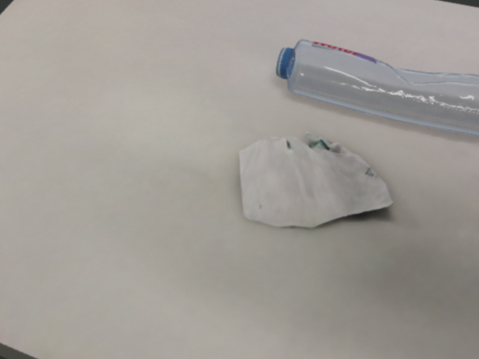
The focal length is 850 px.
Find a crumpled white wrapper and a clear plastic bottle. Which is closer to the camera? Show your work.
Crumpled white wrapper: pixel (286, 187), depth ≈ 78.4 cm
Clear plastic bottle: pixel (311, 65), depth ≈ 86.7 cm
Compare the depths: 78.4 < 86.7
Closer: crumpled white wrapper
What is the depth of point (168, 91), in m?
0.937
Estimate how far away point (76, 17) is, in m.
1.060
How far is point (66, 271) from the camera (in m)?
0.767
